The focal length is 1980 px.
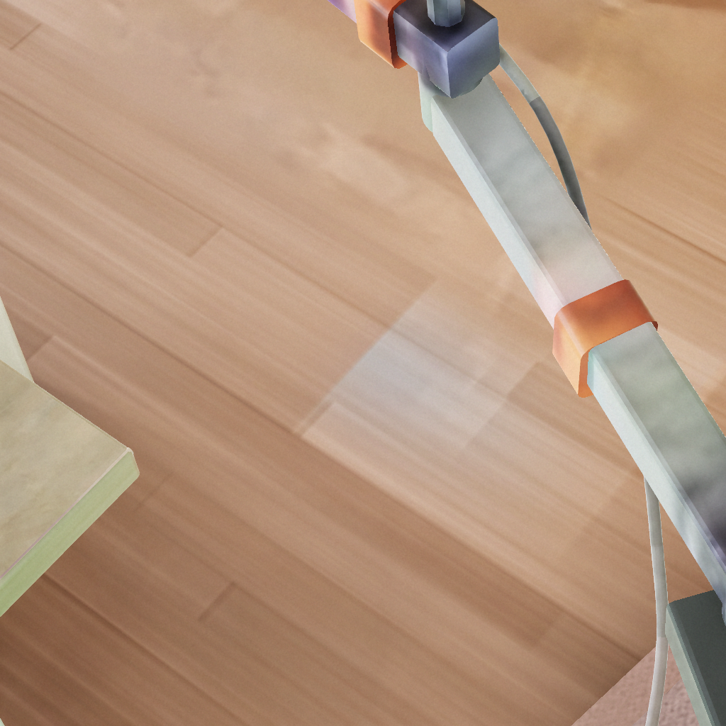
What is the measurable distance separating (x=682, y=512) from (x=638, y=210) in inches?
67.07

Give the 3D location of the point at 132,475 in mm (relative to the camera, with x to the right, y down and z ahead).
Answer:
(-119, 58, 1022)

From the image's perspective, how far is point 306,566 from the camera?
2.022 meters

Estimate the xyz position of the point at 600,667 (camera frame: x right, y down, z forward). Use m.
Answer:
(0.231, 0.296, 1.927)

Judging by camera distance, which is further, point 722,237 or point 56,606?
point 722,237

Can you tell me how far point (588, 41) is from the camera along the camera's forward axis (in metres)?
2.408

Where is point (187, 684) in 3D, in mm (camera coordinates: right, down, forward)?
(-173, 317, 1957)

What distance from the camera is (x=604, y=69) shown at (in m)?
2.379

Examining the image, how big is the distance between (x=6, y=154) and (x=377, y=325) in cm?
53.0

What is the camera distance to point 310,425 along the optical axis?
2121 mm

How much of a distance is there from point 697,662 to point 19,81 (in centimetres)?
200.1

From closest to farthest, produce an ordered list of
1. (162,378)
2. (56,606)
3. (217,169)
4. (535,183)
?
(535,183), (56,606), (162,378), (217,169)

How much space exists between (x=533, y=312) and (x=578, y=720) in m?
0.491

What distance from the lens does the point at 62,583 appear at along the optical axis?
2.036 metres

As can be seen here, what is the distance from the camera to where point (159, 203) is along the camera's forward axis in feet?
7.612

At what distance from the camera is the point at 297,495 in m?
2.071

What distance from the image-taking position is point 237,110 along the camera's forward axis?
2.394m

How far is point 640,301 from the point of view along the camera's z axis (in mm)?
605

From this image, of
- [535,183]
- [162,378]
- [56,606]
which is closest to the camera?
[535,183]

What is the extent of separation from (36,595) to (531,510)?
51.5 cm

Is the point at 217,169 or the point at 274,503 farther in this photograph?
the point at 217,169

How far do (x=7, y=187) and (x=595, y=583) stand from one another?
86.8cm

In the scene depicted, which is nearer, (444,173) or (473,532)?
(473,532)
